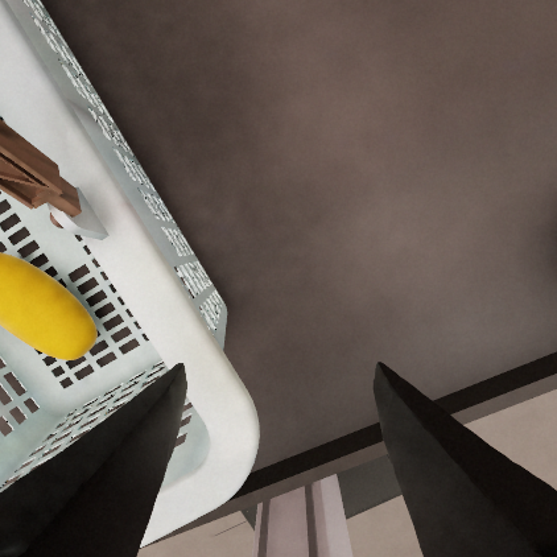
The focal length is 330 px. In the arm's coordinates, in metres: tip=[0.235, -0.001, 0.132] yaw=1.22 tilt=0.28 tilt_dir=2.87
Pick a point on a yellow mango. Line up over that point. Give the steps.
Yellow mango: pixel (61, 326)
Spot straight below the gripper: (286, 278)
Error right in the image ≈ -0.189 m
Error up in the image ≈ -0.034 m
Image right, in the arm's axes = (cos(yaw), sin(yaw)) = (cos(1.22), sin(1.22)) = (0.344, 0.939)
Image up, in the arm's axes = (-sin(yaw), cos(yaw)) = (-0.939, 0.344)
Move = error right · image right + error up · image up = -0.189 · (0.344, 0.939) + (-0.034) · (-0.939, 0.344) = (-0.033, -0.189) m
Goal = tip + move = (0.235, -0.001) + (-0.033, -0.189) = (0.202, -0.190) m
Distance to move = √((-0.033)² + (-0.189)²) = 0.192 m
Lined up to begin with (within 0.02 m)? 0.192 ≥ 0.02, so no
